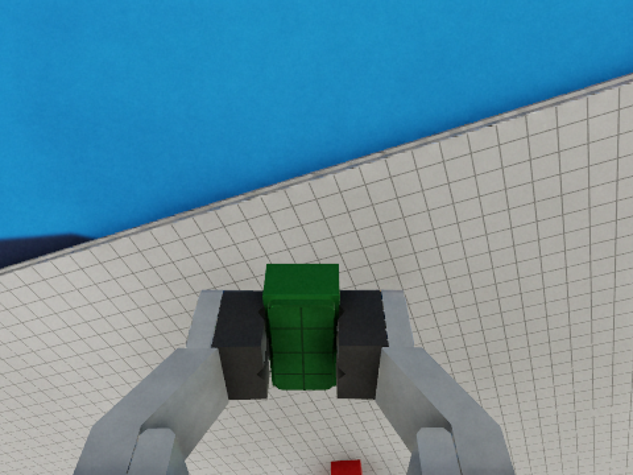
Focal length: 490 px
The distance from the camera to the green toy brick seen at (297, 335) is 10 centimetres.
Straight-line distance, the green toy brick seen at (297, 335) to pixel (149, 36): 9 centimetres.
Measured from the camera, the farther of pixel (330, 420) and pixel (367, 119) is pixel (330, 420).
